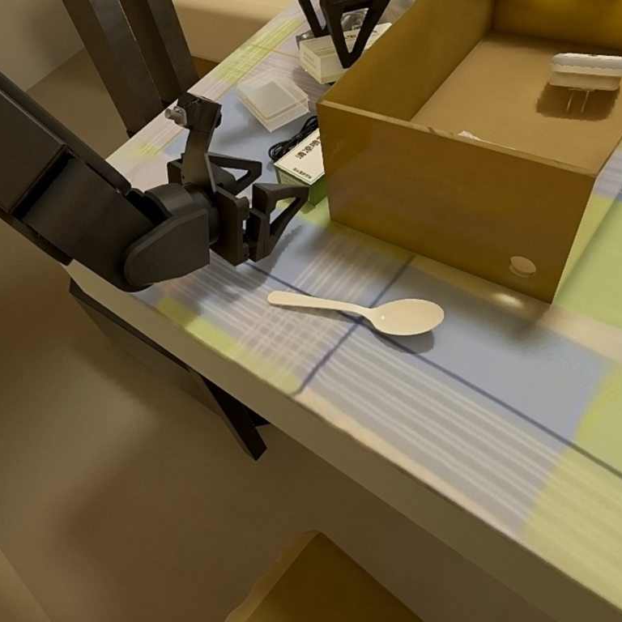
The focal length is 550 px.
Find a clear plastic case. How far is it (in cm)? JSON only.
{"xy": [283, 95], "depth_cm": 63.3}
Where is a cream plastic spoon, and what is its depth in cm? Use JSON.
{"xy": [412, 309], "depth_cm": 44.5}
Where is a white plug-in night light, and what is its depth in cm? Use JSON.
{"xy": [585, 73], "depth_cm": 50.1}
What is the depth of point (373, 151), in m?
0.432
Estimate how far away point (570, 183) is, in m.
0.342
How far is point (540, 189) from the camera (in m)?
0.359
